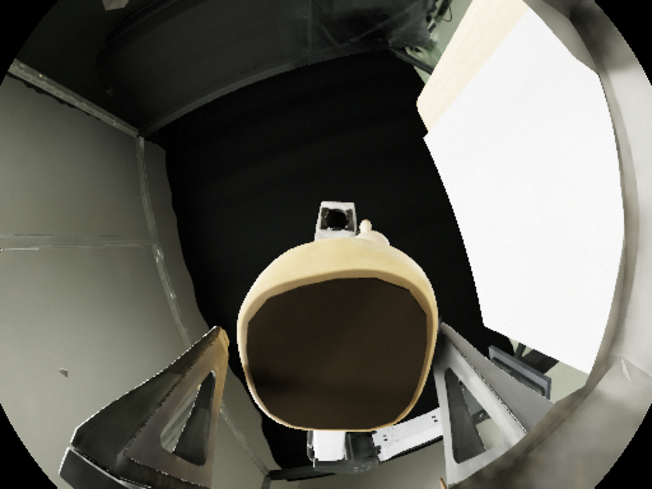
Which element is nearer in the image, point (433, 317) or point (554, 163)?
point (433, 317)

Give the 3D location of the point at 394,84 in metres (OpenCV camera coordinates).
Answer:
(0.471, -1.105, 1.441)

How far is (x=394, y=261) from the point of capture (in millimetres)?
72

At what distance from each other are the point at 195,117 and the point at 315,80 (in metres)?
0.868

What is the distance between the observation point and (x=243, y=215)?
1.423m

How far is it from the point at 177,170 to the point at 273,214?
785mm

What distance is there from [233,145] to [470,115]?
145.1 centimetres

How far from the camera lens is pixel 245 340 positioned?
0.075 meters

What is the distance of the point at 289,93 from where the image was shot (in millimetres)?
1470

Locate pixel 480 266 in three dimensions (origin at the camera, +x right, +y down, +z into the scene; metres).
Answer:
(0.354, 0.051, 0.495)

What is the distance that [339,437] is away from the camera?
1.061 ft

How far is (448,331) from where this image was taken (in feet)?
0.290

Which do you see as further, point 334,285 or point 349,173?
point 349,173

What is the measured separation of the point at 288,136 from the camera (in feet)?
4.801

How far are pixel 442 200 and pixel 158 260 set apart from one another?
166.9cm

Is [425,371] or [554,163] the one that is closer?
[425,371]

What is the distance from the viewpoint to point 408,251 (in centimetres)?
140.1
